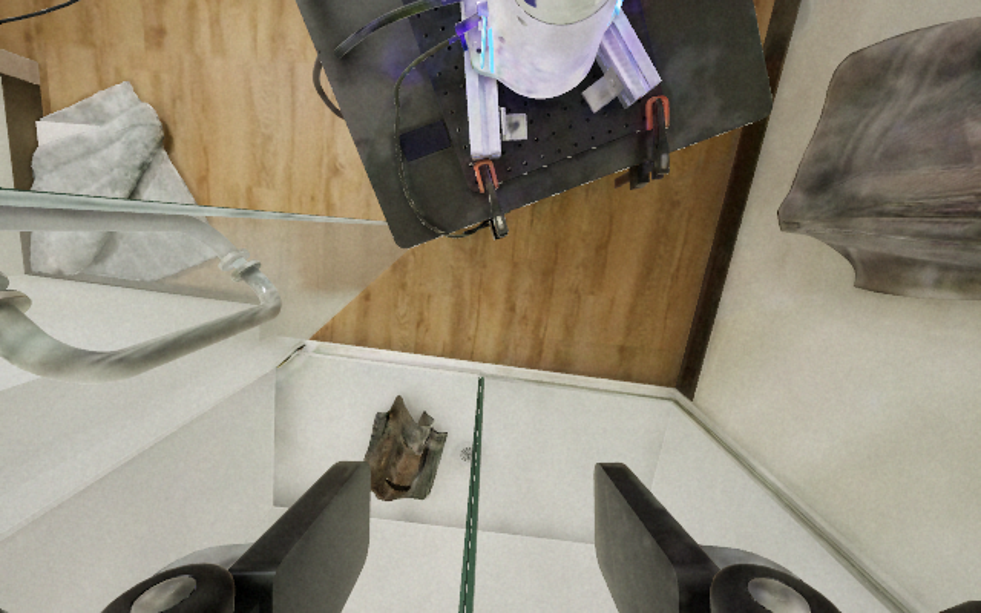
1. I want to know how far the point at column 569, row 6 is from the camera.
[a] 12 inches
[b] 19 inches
a
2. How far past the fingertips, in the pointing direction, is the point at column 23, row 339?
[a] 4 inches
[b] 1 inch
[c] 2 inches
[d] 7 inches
a
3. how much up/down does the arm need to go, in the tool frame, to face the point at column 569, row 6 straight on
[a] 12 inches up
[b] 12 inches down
a
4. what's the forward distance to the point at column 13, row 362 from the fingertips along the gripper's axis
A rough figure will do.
4 inches.
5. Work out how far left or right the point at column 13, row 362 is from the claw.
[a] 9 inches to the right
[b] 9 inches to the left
b
